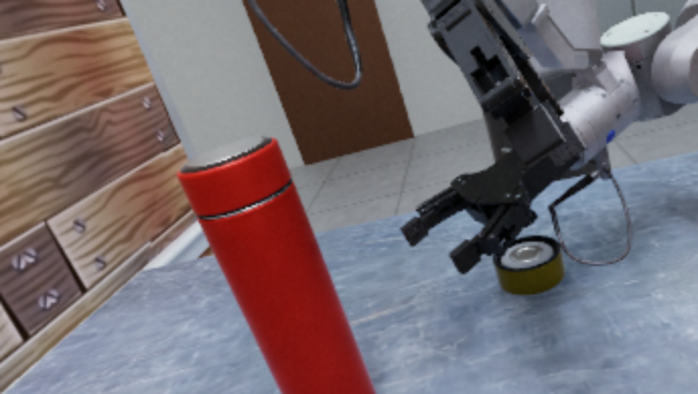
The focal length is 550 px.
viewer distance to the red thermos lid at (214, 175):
34.0 centimeters
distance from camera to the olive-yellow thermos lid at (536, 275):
48.2 centimeters
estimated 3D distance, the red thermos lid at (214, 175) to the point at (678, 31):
38.3 centimeters
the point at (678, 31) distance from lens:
43.0 centimeters
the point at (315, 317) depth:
37.7 centimeters
